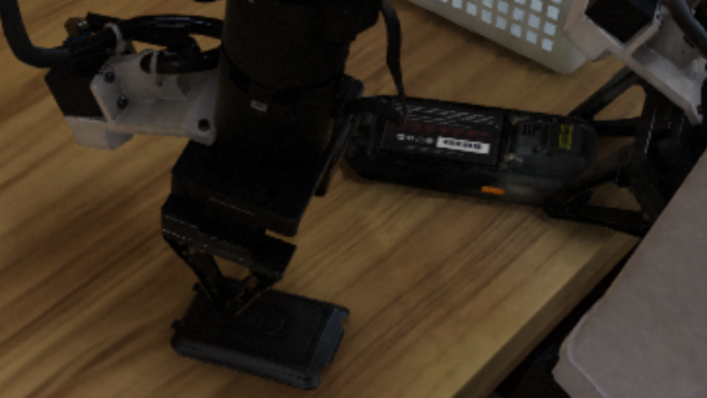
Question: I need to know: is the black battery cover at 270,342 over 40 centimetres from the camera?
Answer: yes

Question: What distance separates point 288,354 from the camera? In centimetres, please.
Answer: From the viewpoint of this photo, point 288,354 is 69.0 centimetres away.

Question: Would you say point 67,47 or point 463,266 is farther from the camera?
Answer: Of point 67,47 and point 463,266, the one with the larger depth is point 463,266.

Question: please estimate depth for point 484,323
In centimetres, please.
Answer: The camera depth at point 484,323 is 72.3 centimetres.

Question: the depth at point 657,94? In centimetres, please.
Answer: Relative to the camera, point 657,94 sits at a depth of 75.0 centimetres.

